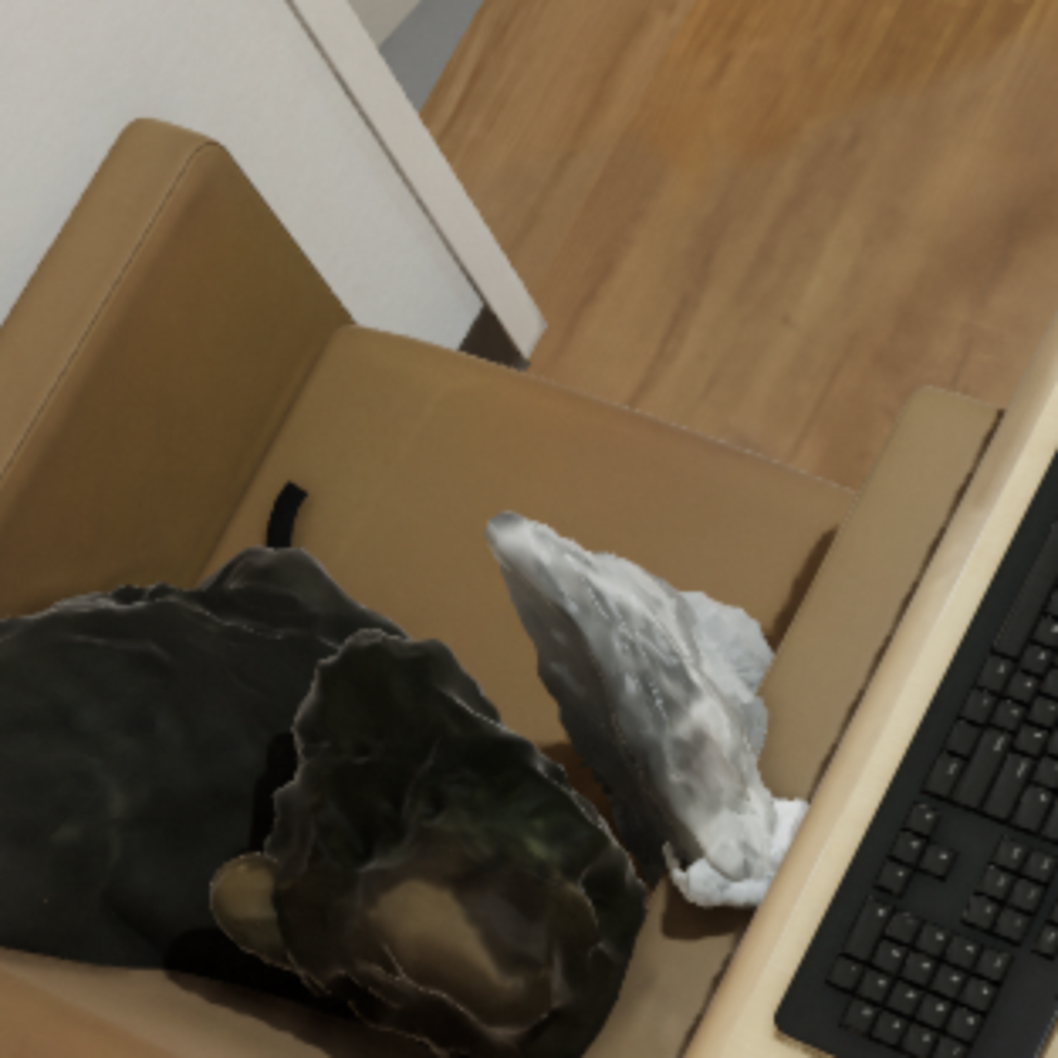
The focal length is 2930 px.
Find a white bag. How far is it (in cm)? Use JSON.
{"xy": [616, 643], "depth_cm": 179.8}
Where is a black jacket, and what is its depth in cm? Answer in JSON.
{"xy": [478, 836], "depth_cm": 173.0}
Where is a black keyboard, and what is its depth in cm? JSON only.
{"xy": [948, 853], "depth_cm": 165.7}
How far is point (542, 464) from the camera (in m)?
2.252
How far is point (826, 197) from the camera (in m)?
2.793
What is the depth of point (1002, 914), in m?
1.630
